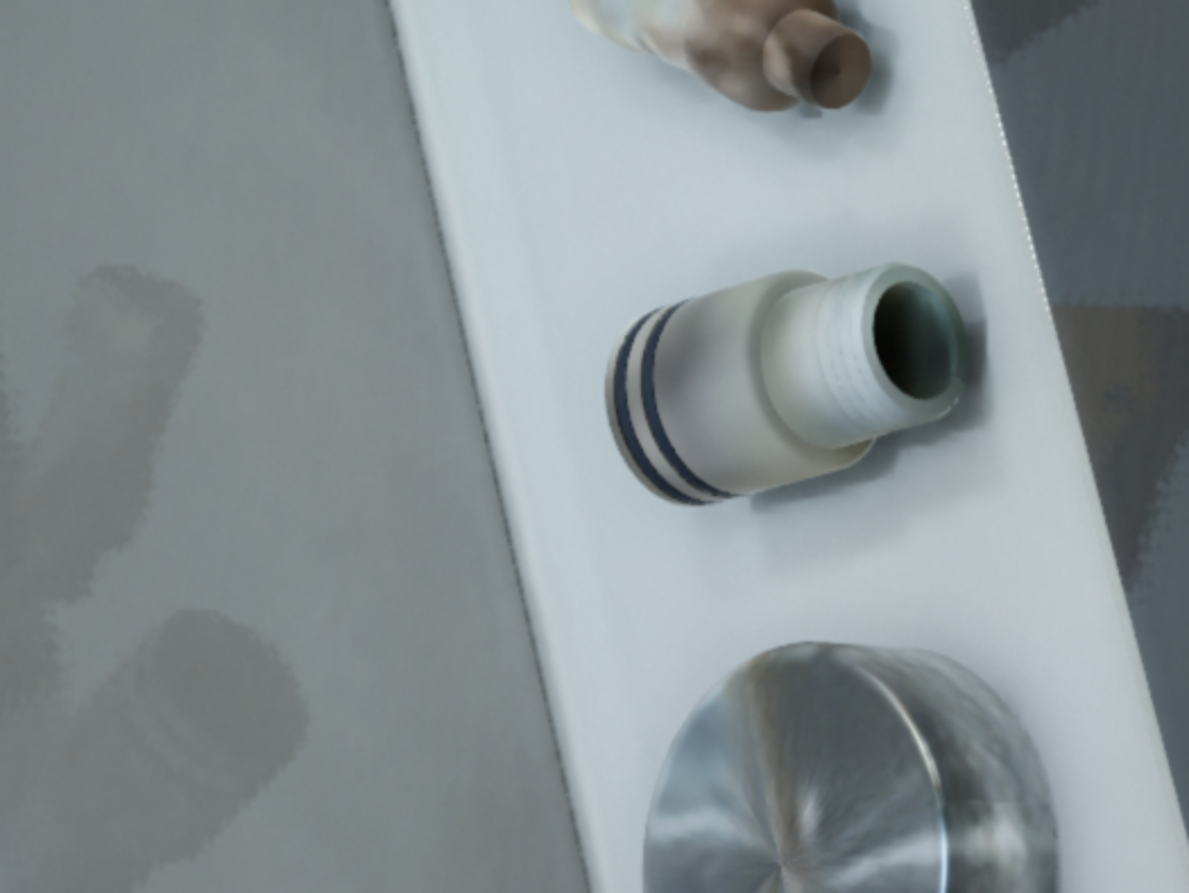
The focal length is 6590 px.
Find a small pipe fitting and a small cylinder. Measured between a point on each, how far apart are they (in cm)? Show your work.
Small pipe fitting: pixel (712, 411), depth ≈ 82.4 cm
Small cylinder: pixel (753, 53), depth ≈ 83.7 cm
Gap in the image plane ≈ 4.6 cm
Depth gap = 83.7 - 82.4 = 1.3 cm
Straight-line distance = √(gap in the image plane² + depth gap²) = √(4.6² + 1.3²) = 4.8 cm
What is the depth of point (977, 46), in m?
0.832
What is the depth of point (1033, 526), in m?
0.816
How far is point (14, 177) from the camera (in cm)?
85.4
